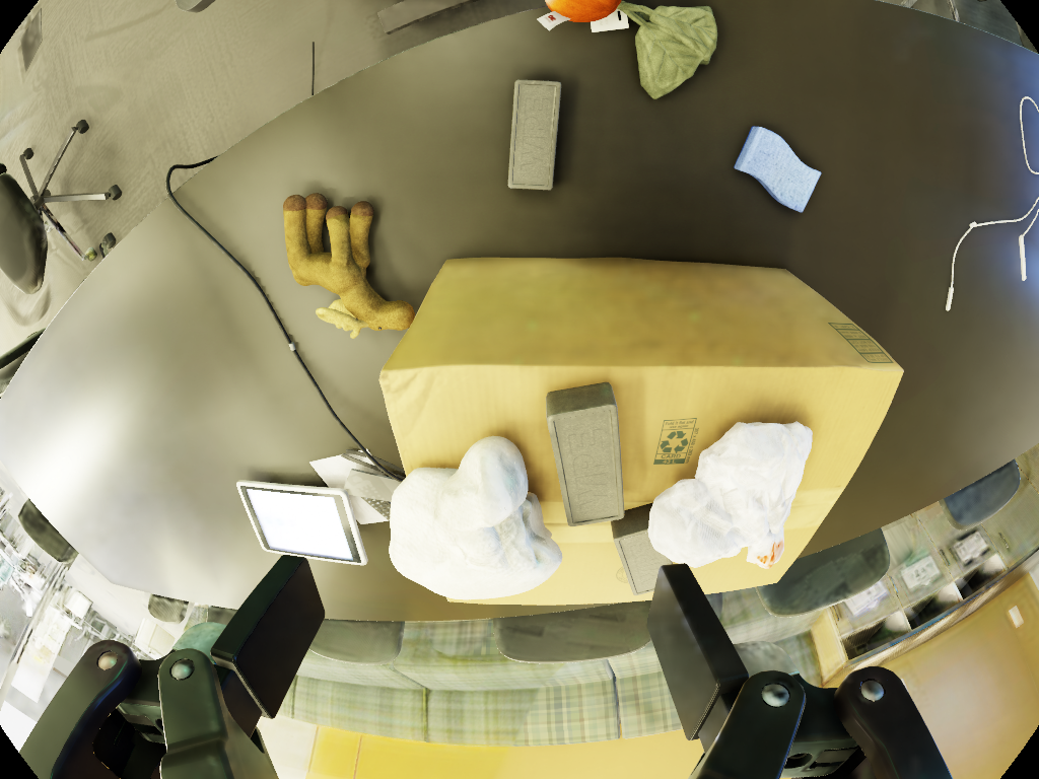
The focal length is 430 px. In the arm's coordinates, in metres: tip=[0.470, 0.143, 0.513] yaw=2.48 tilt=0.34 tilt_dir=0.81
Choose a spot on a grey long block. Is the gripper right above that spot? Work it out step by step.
Grey long block: pixel (529, 122)
Going straight down, the gripper lands at: (524, 210)
Gap right in the picture ≈ 0.006 m
Gap up in the picture ≈ 0.108 m
Picture right, in the arm's axes = (cos(yaw), sin(yaw)) = (cos(2.48), sin(2.48)) = (-0.789, 0.614)
Picture up, in the arm's axes = (-sin(yaw), cos(yaw)) = (-0.614, -0.789)
Move = gap right * picture right + gap up * picture up = 0.006 * (-0.789, 0.614) + 0.108 * (-0.614, -0.789) = (-0.071, -0.082) m
New position = tip + move = (0.470, 0.143) + (-0.071, -0.082) = (0.399, 0.061) m
Distance to move = sqrt((-0.071)^2 + (-0.082)^2) = 0.108 m
Lined up (within 0.02 m)? 0.108 >= 0.02, so no
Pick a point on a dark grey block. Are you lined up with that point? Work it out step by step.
Dark grey block: pixel (579, 419)
Going straight down, the gripper lands at: (524, 210)
Gap right in the picture ≈ 0.046 m
Gap up in the picture ≈ -0.085 m
Picture right, in the arm's axes = (cos(yaw), sin(yaw)) = (cos(2.48), sin(2.48)) = (-0.789, 0.614)
Picture up, in the arm's axes = (-sin(yaw), cos(yaw)) = (-0.614, -0.789)
Move = gap right * picture right + gap up * picture up = 0.046 * (-0.789, 0.614) + (-0.085) * (-0.614, -0.789) = (0.016, 0.095) m
New position = tip + move = (0.470, 0.143) + (0.016, 0.095) = (0.486, 0.238) m
Distance to move = sqrt(0.016^2 + 0.095^2) = 0.096 m
Lined up (within 0.02 m)? 0.096 >= 0.02, so no
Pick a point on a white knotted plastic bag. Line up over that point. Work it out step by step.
White knotted plastic bag: pixel (751, 484)
Going straight down, the gripper lands at: (524, 210)
Gap right in the picture ≈ 0.184 m
Gap up in the picture ≈ -0.129 m
Picture right, in the arm's axes = (cos(yaw), sin(yaw)) = (cos(2.48), sin(2.48)) = (-0.789, 0.614)
Picture up, in the arm's axes = (-sin(yaw), cos(yaw)) = (-0.614, -0.789)
Move = gap right * picture right + gap up * picture up = 0.184 * (-0.789, 0.614) + (-0.129) * (-0.614, -0.789) = (-0.066, 0.215) m
New position = tip + move = (0.470, 0.143) + (-0.066, 0.215) = (0.404, 0.358) m
Distance to move = sqrt((-0.066)^2 + 0.215^2) = 0.225 m
Lined up before the move (within 0.02 m)? 0.225 >= 0.02, so no
